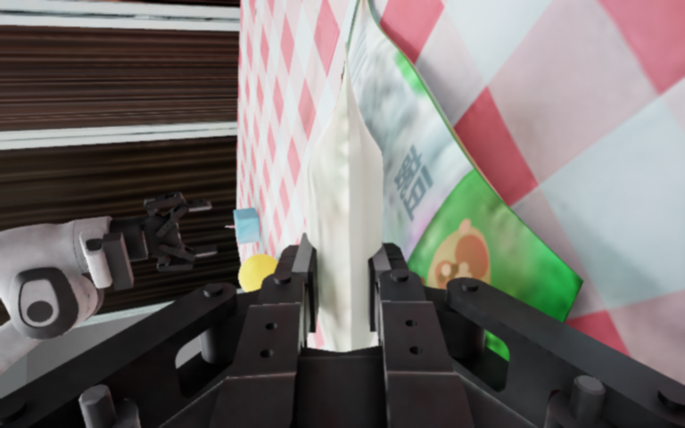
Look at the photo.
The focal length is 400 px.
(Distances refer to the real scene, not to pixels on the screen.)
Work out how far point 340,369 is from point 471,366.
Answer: About 4.6 cm
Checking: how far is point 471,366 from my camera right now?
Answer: About 10.8 cm
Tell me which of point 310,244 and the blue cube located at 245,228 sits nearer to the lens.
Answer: Point 310,244
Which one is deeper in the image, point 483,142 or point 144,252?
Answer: Point 144,252
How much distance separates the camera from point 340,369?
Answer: About 8.1 cm
